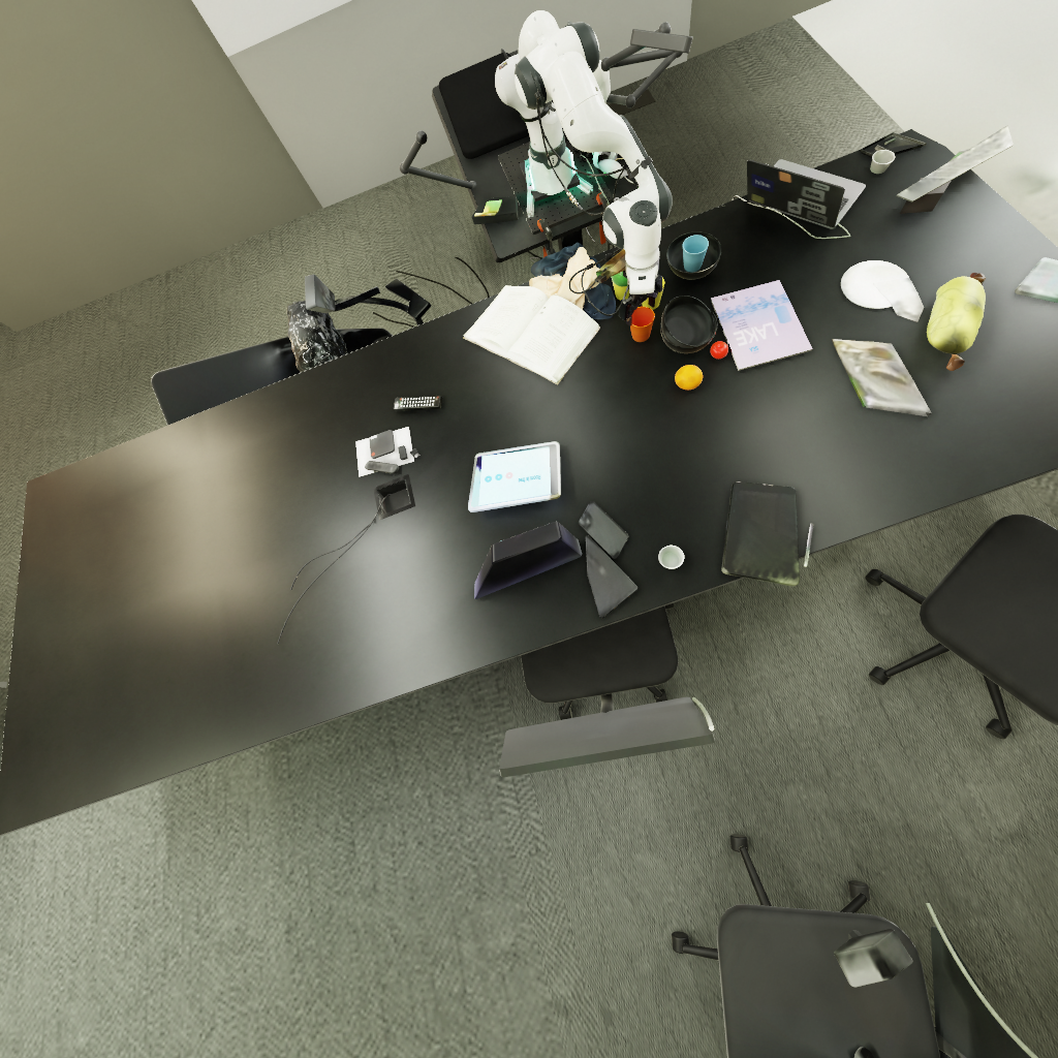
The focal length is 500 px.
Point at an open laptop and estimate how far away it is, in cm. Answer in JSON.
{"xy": [813, 205], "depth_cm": 154.0}
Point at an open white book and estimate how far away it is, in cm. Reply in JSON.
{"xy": [553, 341], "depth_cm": 160.4}
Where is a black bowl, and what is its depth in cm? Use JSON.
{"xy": [690, 321], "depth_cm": 156.2}
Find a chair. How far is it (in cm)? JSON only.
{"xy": [862, 1007], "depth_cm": 118.2}
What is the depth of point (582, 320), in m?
1.625
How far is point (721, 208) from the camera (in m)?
1.715
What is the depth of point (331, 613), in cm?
149.1
